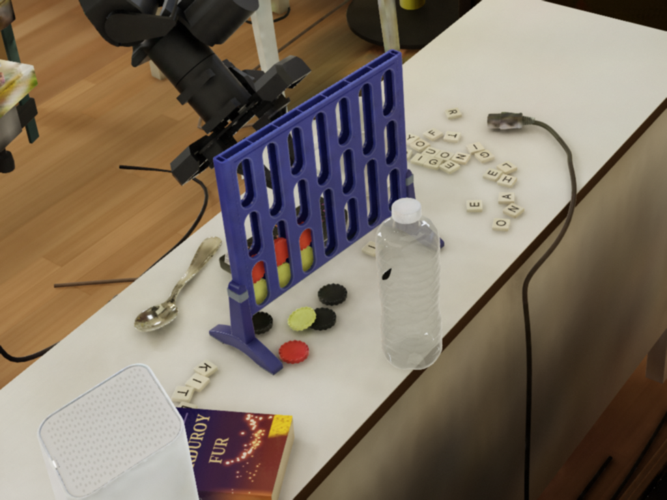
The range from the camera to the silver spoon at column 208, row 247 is 154 cm.
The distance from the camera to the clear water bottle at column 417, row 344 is 132 cm.
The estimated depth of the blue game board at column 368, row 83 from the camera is 136 cm.
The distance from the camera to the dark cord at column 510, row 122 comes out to 168 cm.
